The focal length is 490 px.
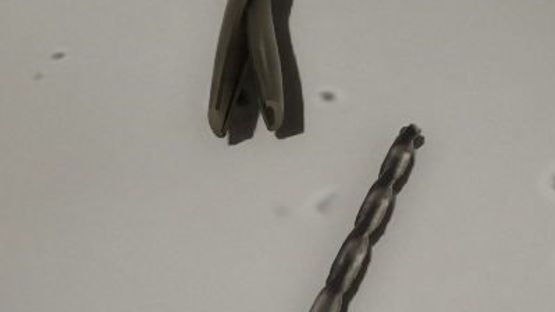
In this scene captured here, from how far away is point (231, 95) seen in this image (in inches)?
5.29

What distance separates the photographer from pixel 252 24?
131 mm

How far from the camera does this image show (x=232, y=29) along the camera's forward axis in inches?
5.04

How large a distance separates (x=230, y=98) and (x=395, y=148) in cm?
4.6

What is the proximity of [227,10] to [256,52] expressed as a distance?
0.019 m

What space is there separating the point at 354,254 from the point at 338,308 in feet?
0.039

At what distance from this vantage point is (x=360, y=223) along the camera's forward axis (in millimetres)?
105

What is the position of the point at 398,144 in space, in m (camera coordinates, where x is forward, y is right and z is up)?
(0.117, 0.029, 0.003)

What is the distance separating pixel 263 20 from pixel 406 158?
54 mm

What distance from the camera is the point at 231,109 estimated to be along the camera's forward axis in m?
0.131

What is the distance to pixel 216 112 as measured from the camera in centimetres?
11.8

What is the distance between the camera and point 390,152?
11.7cm

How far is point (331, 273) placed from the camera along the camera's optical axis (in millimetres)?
100

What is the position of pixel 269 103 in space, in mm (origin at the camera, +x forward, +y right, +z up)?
(117, -2, 12)

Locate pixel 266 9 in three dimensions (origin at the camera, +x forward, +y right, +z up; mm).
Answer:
(140, -3, 41)

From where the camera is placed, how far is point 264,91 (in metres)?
0.117

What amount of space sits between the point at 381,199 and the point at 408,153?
0.015m

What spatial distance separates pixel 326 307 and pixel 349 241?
0.049ft
